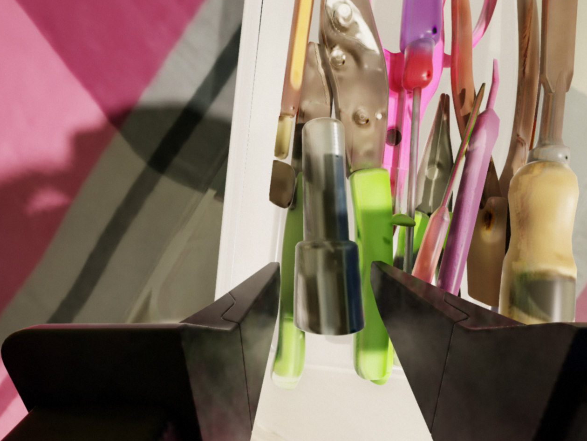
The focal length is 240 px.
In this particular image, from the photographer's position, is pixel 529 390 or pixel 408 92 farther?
pixel 408 92

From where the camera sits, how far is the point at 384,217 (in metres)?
0.117

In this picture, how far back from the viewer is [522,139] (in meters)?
0.129

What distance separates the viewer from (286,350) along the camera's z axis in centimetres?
11.8

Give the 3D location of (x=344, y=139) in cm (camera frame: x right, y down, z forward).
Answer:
(2.4, -3.8, 11.7)

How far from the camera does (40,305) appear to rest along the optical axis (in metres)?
0.153

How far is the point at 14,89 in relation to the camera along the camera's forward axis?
155 mm

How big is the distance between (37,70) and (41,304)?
0.479 ft

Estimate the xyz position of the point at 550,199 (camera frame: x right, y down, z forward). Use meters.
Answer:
(0.107, -0.009, 0.100)

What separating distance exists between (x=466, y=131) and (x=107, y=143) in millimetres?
203

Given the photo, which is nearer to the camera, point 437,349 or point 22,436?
point 22,436

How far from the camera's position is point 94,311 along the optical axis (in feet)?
0.499

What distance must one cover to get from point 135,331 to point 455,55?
176mm

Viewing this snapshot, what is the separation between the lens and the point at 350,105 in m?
0.125

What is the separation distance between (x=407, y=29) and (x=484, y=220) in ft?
0.343

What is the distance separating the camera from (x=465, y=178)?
118 mm

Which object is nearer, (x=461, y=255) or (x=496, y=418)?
(x=496, y=418)
